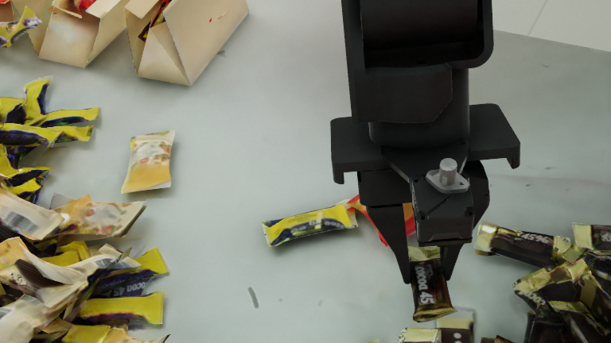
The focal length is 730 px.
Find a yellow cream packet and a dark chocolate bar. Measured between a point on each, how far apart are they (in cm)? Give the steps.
Yellow cream packet: pixel (154, 158), depth ≈ 60.8 cm
Dark chocolate bar: pixel (587, 327), depth ≈ 42.5 cm
Difference in the image plane ≈ 30.8 cm
Depth difference = 60.8 − 42.5 = 18.3 cm
Straight-line distance = √(difference in the image plane² + depth difference²) = √(30.8² + 18.3²) = 35.8 cm
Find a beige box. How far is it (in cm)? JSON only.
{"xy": [178, 59], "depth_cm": 68.5}
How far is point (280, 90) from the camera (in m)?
0.673
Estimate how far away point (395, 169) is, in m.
0.377
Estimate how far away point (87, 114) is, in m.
0.670
